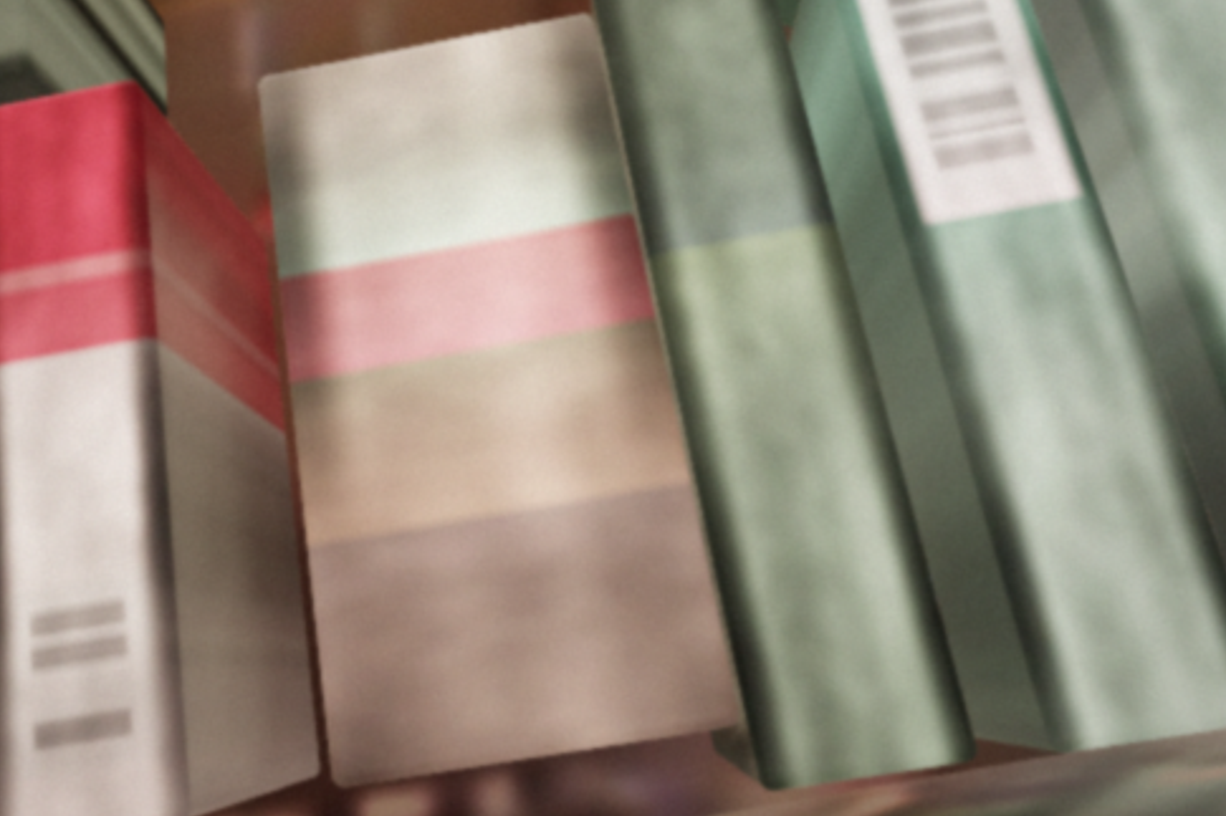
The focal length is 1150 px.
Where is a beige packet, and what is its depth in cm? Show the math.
Pixel: (519, 612)
Edge pixels: (426, 46), (537, 757)
Size in pixels = sqrt((537 - 426)^2 + (757 - 46)^2) = 720 px
Real size: about 7.8 cm
Distance from the camera = focal length * real size / size in pixels = 1150 * 7.8 / 720 = 12.5 cm
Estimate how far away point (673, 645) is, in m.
0.112
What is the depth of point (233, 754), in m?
0.127
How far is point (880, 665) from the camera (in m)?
0.107
